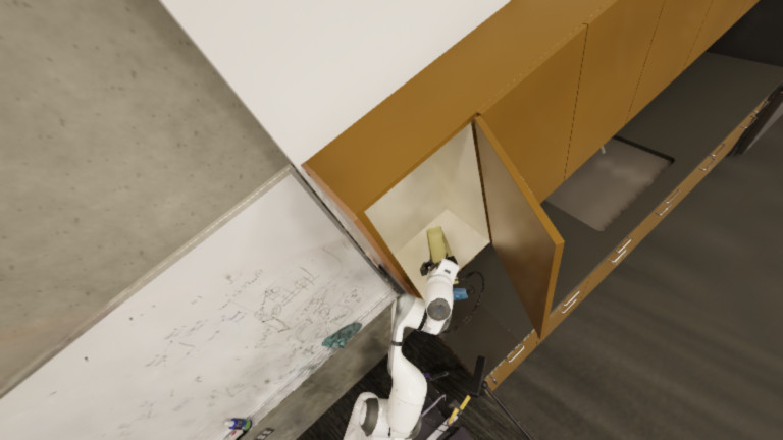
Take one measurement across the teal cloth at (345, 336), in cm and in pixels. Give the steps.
Real span ~ 23.4 cm
Edges: (328, 347), (361, 326)
Span in pixels = sqrt((361 - 328)**2 + (347 - 326)**2) = 39 px
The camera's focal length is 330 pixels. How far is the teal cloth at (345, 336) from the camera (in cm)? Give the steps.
Depth = focal length * real span / span in pixels = 330 * 23.4 / 39 = 198.0 cm
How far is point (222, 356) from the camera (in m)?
1.575
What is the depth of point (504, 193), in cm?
93.7
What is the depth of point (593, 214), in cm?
203.6
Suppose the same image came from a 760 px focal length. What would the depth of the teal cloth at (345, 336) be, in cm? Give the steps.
Depth = focal length * real span / span in pixels = 760 * 23.4 / 39 = 456.0 cm
